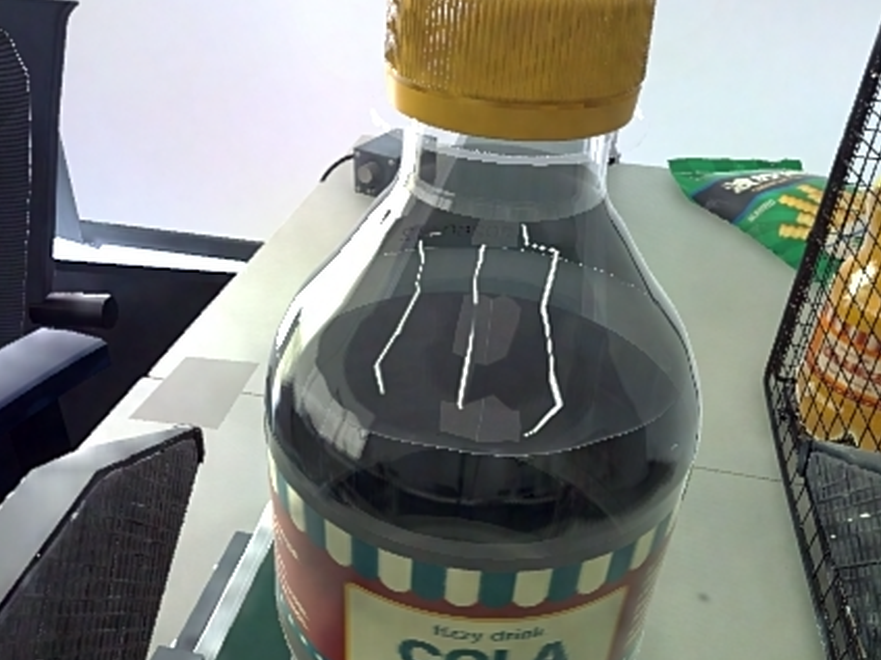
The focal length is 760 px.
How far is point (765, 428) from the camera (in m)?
0.375
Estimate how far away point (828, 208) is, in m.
0.357
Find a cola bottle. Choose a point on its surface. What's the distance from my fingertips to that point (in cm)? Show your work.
Where the fingertips would meet: at (510, 421), depth ~ 10.7 cm
Cola bottle: at (539, 526), depth ~ 8.4 cm
Ahead = object depth - fingertip depth = 8.4 - 10.7 = -2.3 cm
Right of the fingertips ~ 0.1 cm
Down from the fingertips ~ 0.9 cm
Total distance = sqrt(ahead**2 + right**2 + down**2) = sqrt((-2.3)**2 + 0.1**2 + 0.9**2) = 2.5 cm
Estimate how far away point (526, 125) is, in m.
0.076
